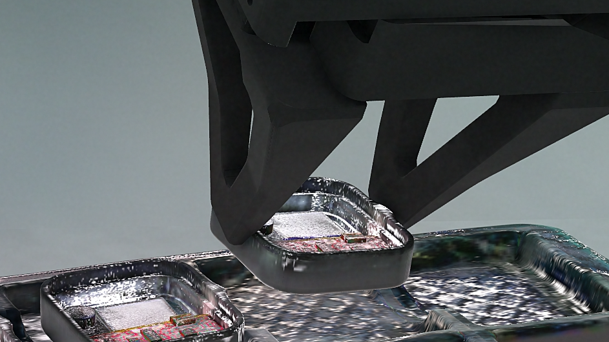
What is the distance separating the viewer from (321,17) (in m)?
0.497

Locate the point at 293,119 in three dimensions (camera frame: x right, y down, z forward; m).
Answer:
(-0.002, -0.010, 0.515)

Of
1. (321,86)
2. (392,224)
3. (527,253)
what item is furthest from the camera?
(527,253)

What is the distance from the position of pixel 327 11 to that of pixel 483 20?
0.036m

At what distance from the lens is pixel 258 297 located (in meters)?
0.613

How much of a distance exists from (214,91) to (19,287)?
67mm

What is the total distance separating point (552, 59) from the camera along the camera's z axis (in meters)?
0.534

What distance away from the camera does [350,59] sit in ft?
1.680

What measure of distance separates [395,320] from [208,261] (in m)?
0.047

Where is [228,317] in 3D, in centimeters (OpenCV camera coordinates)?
(-1.7, 3.3, 57.6)

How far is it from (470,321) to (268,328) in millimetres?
47

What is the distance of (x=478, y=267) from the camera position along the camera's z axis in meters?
0.646

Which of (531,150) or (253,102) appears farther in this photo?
(531,150)

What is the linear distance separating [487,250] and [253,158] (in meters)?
0.118

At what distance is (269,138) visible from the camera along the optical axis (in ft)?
1.720

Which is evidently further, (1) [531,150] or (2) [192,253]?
(2) [192,253]

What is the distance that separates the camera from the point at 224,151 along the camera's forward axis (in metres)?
0.576

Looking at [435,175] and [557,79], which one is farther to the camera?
[435,175]

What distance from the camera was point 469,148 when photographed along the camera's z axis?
0.570 m

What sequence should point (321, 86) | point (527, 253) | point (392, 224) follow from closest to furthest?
point (321, 86)
point (392, 224)
point (527, 253)

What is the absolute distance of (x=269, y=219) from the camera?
1.874 feet

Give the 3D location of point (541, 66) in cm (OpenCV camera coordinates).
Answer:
(4.9, -2.2, 53.4)

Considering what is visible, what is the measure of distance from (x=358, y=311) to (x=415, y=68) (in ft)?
0.355
